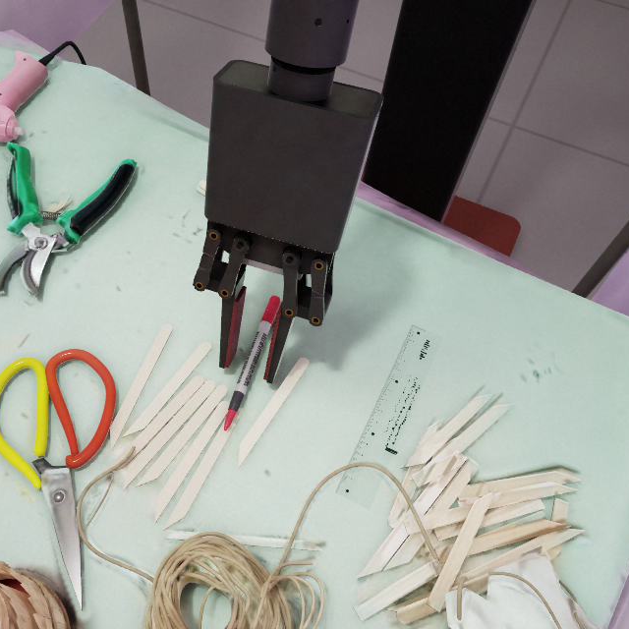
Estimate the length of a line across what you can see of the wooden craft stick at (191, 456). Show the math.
Real span ≈ 10.0 cm
Edge pixels: (156, 510), (227, 401)
Apparent span = sqrt((227 - 156)^2 + (510 - 401)^2) = 130 px
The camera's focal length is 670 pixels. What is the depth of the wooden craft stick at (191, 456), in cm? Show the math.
Distance from the camera = focal length * real span / apparent span = 670 * 10.0 / 130 = 51.5 cm
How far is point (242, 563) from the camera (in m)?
0.458
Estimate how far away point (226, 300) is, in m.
0.492
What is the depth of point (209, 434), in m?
0.520
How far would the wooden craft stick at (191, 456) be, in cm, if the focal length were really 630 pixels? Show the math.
Distance from the camera = focal length * real span / apparent span = 630 * 10.0 / 130 = 48.5 cm
